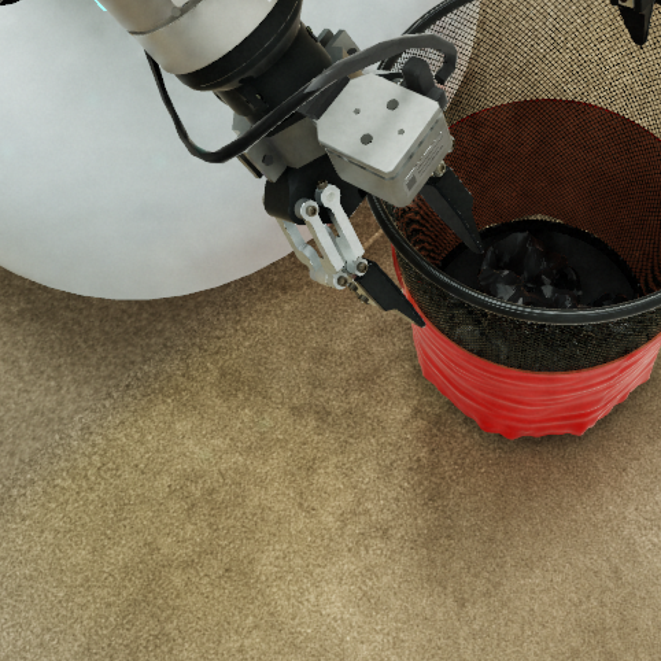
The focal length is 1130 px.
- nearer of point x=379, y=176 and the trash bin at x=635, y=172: point x=379, y=176
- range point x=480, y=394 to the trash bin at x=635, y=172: 196 mm
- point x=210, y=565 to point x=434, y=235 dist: 304 mm
